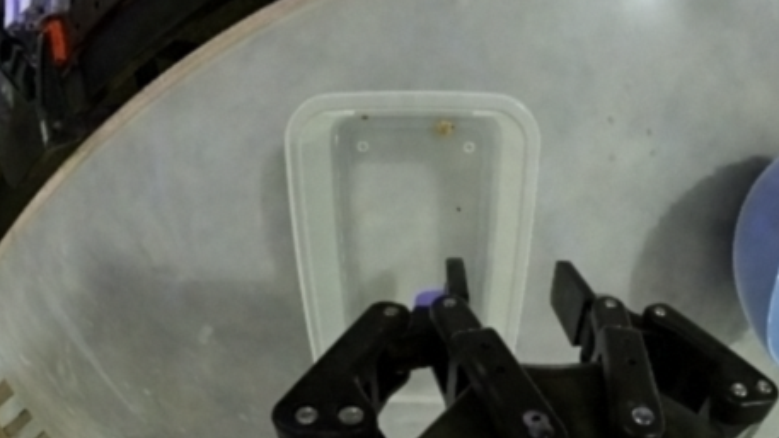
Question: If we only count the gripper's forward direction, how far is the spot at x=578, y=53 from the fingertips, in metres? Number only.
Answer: 0.046

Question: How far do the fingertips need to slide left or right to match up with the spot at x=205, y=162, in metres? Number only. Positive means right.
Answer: -0.168

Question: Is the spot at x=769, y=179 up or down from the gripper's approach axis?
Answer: up

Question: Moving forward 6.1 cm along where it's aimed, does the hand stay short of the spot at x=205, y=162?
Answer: no

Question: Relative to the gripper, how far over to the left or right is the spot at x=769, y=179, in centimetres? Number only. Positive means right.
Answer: 15.8

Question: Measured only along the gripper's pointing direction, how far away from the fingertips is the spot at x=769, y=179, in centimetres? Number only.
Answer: 0.7

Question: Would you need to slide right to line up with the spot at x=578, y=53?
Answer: yes

